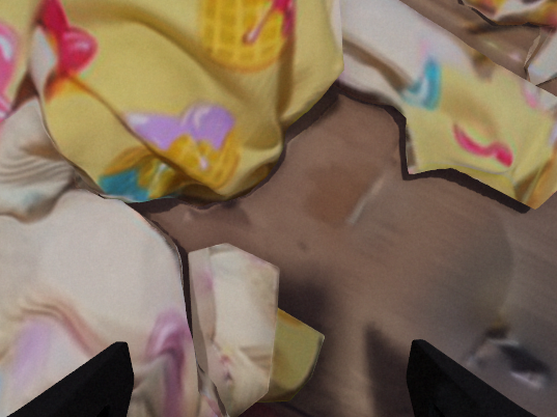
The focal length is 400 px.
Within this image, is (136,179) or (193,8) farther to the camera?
(136,179)

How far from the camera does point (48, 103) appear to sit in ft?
0.500

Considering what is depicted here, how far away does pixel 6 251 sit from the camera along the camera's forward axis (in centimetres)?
16.6

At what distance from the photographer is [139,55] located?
15.8cm

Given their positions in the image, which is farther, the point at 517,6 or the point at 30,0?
the point at 517,6

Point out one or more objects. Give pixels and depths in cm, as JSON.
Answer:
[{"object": "yellow fabric scrap", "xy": [514, 115], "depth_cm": 18.5}, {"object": "cream offcut", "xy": [232, 294], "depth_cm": 20.0}]

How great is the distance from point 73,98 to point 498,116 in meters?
0.181

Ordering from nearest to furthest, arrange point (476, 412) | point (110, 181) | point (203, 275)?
point (476, 412) → point (110, 181) → point (203, 275)

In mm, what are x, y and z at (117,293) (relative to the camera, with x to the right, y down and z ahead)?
(-65, 34, 160)

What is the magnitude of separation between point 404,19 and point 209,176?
0.125 m

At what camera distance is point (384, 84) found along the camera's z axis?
0.201 metres

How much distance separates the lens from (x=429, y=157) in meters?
0.189

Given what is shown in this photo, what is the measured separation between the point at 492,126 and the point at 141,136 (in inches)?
5.93

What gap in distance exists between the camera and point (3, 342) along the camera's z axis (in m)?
0.153

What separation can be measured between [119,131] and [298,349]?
0.432 ft

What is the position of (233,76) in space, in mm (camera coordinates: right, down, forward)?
(-17, -51, 153)

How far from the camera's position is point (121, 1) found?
0.146m

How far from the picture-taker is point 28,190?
165 mm
